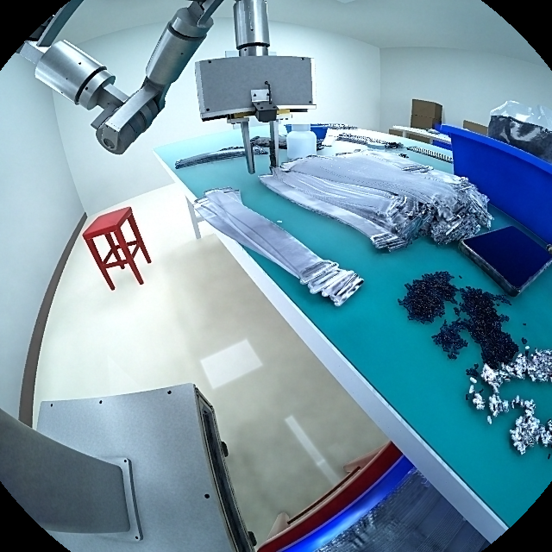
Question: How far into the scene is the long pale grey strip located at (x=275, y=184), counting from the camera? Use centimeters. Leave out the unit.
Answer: 31.7

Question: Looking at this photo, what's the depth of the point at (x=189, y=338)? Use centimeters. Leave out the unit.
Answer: 106.8

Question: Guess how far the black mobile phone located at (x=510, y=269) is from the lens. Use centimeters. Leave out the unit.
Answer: 14.3

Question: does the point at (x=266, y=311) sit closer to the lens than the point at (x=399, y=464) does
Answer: Nope.

